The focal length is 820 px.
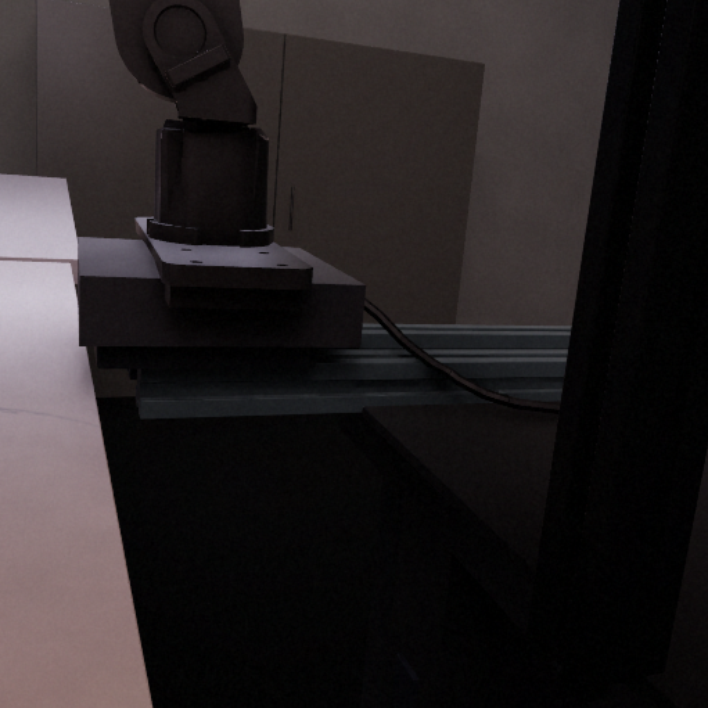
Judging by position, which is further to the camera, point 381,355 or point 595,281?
point 381,355

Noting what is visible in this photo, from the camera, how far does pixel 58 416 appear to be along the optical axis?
1.236 feet

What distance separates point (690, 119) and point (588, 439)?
9.1cm

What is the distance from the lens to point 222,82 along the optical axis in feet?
1.350

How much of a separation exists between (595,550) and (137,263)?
11.56 inches

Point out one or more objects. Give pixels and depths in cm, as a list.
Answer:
- black wire (383,316): 48.4 cm

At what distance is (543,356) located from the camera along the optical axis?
0.527m

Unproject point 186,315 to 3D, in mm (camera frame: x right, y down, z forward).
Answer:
(-81, -19, 406)

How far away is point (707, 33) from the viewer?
0.620 feet

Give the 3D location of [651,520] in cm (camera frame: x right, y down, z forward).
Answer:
(8.4, 4.7, 22.9)

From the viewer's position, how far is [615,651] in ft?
0.780

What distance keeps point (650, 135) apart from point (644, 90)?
0.017m

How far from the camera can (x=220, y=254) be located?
1.354 ft

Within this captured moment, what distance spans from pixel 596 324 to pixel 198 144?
0.889 feet

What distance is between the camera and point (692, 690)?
232mm

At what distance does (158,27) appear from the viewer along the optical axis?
40.1 cm

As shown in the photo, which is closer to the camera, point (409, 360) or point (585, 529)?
point (585, 529)

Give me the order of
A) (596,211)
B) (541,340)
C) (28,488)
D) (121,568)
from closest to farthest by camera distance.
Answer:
(596,211), (121,568), (28,488), (541,340)
